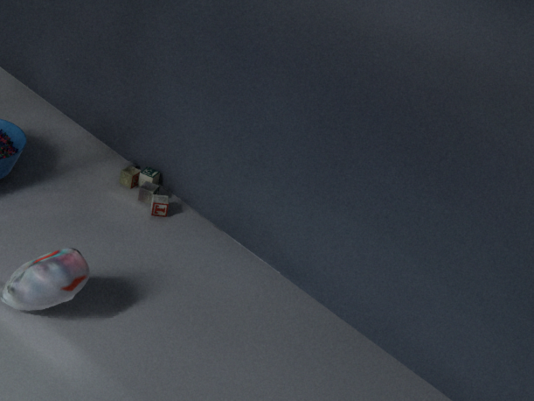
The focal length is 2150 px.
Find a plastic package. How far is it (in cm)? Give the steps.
Pixel: (33, 291)
Opposite edges: (0, 297), (88, 266)
Span in pixels = √((88 - 0)² + (297 - 266)²) = 93 px
True span ≈ 17.0 cm
Depth = focal length · true span / span in pixels = 2150 · 17.0 / 93 = 393.0 cm
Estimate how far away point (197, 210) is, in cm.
413.1
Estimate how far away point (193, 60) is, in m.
4.030
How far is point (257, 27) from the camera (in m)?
3.867
